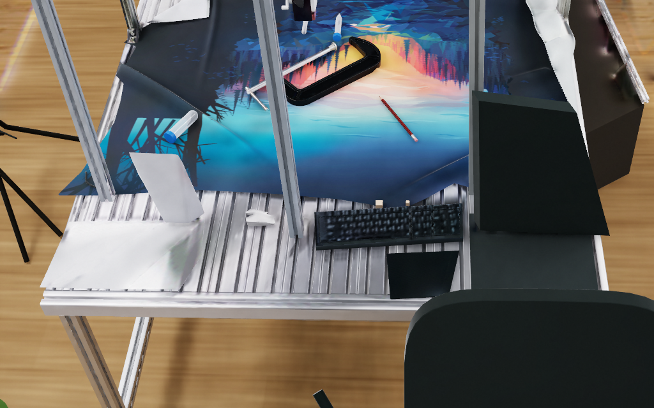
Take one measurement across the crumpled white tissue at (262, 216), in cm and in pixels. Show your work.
Actual size ≈ 6.2 cm
Edge pixels: (246, 218), (273, 216)
Size in pixels = √((273 - 246)² + (218 - 216)²) = 27 px
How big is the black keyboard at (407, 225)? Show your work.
Actual size ≈ 32.5 cm
Edge pixels: (314, 231), (462, 222)
Size in pixels = √((462 - 314)² + (231 - 222)²) = 148 px
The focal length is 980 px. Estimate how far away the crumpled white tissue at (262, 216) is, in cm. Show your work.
Distance from the camera = focal length · actual size / size in pixels = 980 · 6.2 / 27 = 225.0 cm
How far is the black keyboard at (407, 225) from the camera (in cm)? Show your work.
Distance from the camera = focal length · actual size / size in pixels = 980 · 32.5 / 148 = 215.2 cm
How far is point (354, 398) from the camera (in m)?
2.761
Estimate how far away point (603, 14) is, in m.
3.303
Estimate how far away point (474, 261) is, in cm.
210.4
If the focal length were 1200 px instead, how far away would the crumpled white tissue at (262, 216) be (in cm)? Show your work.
Distance from the camera = focal length · actual size / size in pixels = 1200 · 6.2 / 27 = 275.6 cm
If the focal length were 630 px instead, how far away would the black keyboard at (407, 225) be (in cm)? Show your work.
Distance from the camera = focal length · actual size / size in pixels = 630 · 32.5 / 148 = 138.3 cm
